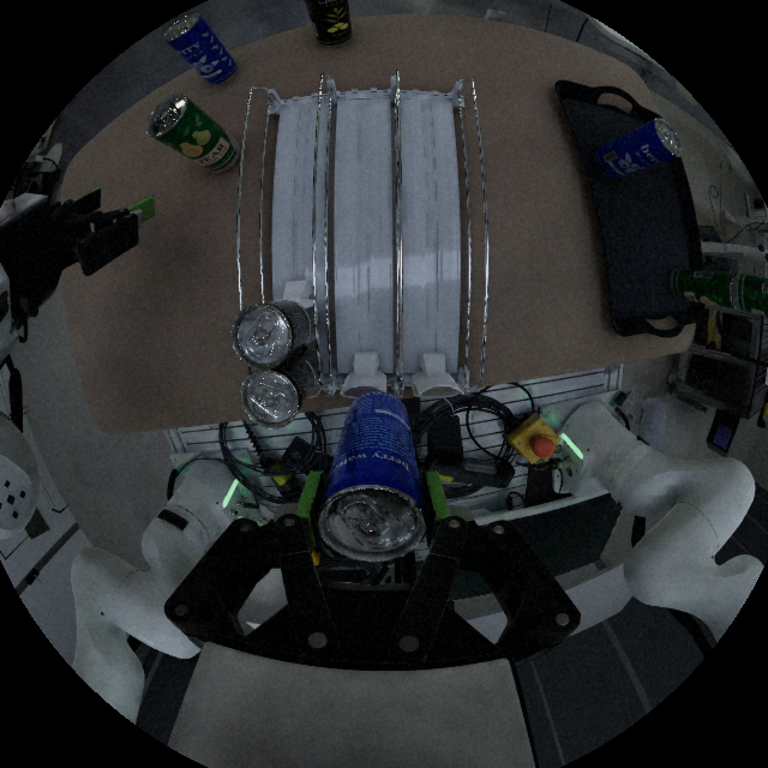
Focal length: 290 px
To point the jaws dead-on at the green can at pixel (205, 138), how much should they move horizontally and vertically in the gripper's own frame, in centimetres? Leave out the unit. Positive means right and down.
[-18.0, -28.9]
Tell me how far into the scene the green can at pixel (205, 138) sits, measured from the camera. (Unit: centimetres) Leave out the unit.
18.4
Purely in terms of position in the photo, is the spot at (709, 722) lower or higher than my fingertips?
lower
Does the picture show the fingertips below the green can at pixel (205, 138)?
yes
